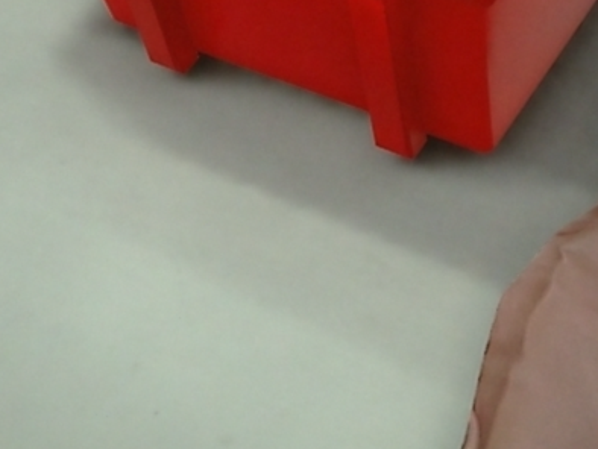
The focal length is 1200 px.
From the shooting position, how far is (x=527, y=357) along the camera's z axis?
285mm

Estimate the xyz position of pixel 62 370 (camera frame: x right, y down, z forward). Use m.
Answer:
(-0.066, 0.041, 0.339)

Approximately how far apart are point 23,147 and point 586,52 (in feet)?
0.607

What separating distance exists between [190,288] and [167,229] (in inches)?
0.96

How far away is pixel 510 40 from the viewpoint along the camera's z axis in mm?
337

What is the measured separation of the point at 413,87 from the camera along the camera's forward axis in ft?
1.135

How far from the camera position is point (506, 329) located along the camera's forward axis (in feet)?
0.945

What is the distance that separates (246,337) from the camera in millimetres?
335

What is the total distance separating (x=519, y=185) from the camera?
351 millimetres

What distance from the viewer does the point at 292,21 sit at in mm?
361

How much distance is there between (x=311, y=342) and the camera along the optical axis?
0.331 m

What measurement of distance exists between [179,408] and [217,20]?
129 mm

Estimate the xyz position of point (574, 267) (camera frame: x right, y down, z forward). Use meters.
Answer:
(0.070, 0.011, 0.305)

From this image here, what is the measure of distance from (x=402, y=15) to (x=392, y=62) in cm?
1.3

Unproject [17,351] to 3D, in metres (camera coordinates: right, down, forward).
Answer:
(-0.081, 0.036, 0.346)

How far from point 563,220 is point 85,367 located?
0.462ft

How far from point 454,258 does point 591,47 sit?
0.091 meters

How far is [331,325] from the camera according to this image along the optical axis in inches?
13.10
